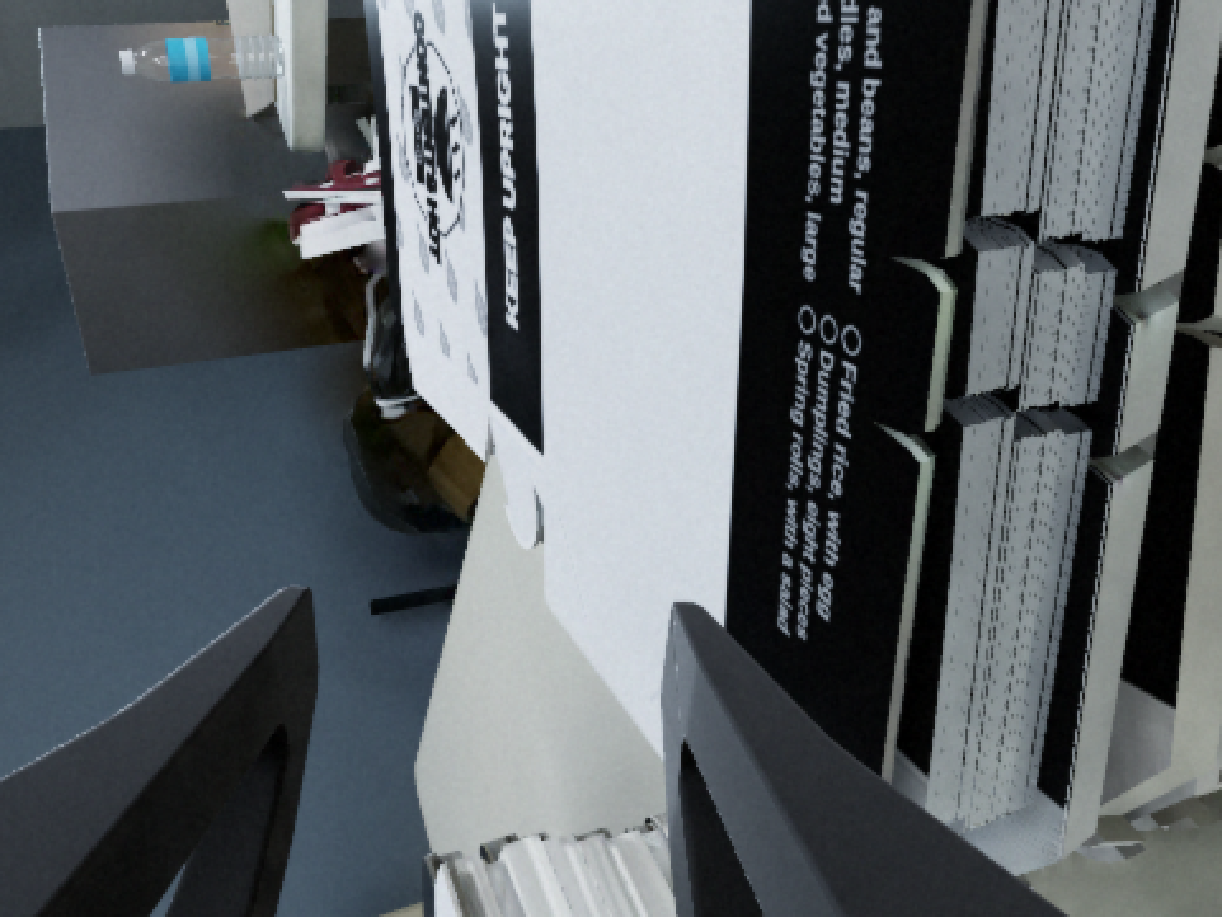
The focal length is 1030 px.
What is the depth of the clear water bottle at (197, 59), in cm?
129.1
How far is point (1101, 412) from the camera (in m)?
0.161
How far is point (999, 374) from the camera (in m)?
0.150
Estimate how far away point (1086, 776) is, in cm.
18.3
